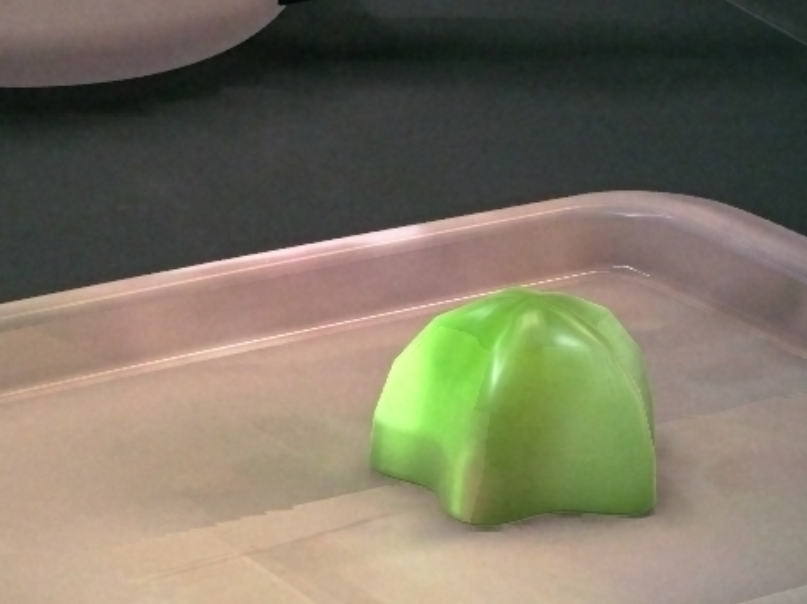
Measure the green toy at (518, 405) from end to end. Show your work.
True size ~ 3.9 cm
Endpoints: (374, 411), (654, 400)
Size in the image = sqrt((654 - 374)**2 + (411 - 400)**2) = 280 px
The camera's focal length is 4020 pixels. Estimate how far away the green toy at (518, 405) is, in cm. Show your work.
Distance from the camera = focal length * true size / size in the image = 4020 * 3.9 / 280 = 56.0 cm
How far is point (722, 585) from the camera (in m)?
0.52
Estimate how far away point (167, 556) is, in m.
0.53
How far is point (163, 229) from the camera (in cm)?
66.9
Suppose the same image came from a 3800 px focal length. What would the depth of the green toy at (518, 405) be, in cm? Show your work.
Distance from the camera = focal length * true size / size in the image = 3800 * 3.9 / 280 = 52.9 cm
